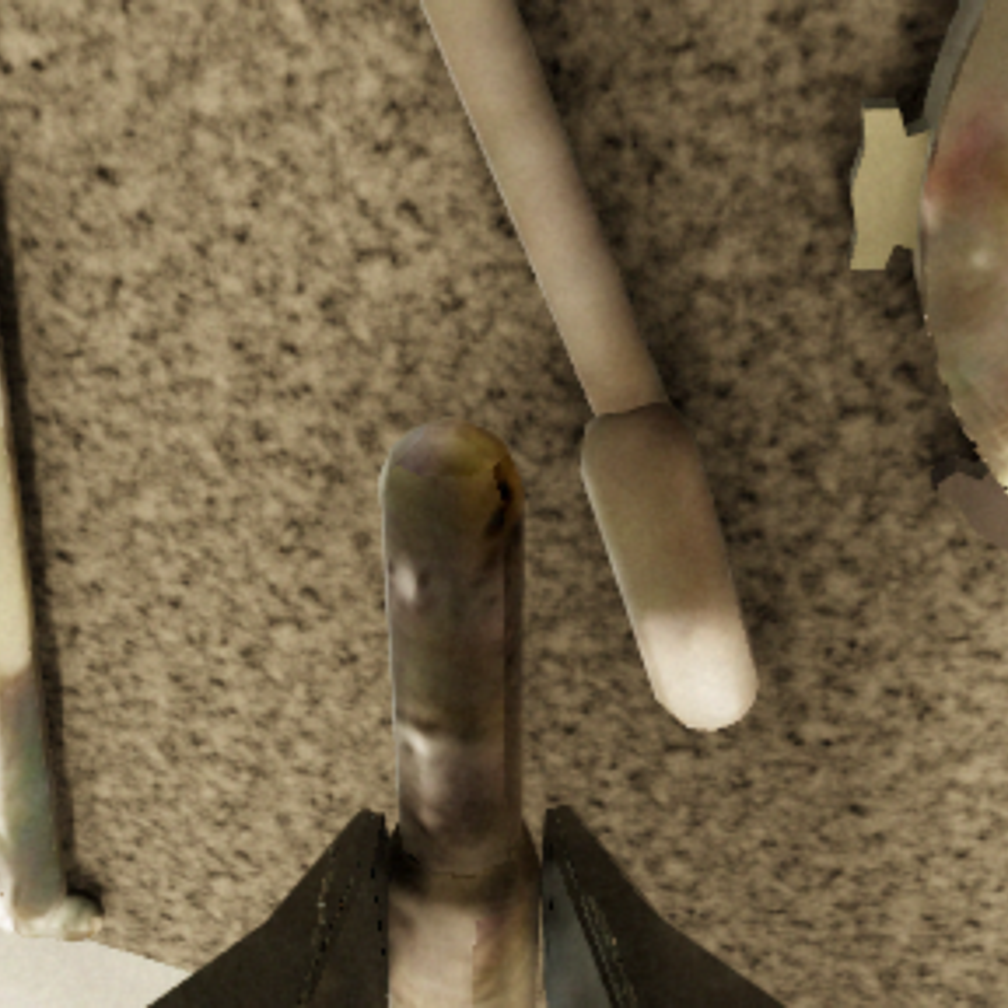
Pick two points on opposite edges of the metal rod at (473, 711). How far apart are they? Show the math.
Physical size ~ 1.3 cm
Edges: (392, 713), (524, 711)
Apparent size = sqrt((524 - 392)**2 + (713 - 711)**2) = 132 px
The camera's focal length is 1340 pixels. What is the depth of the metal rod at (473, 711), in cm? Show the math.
Distance from the camera = focal length * physical size / apparent size = 1340 * 1.3 / 132 = 13.2 cm
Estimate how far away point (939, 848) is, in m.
0.209
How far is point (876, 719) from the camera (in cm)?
19.6
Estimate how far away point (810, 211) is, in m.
0.155
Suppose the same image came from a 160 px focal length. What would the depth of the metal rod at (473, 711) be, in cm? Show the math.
Distance from the camera = focal length * physical size / apparent size = 160 * 1.3 / 132 = 1.6 cm
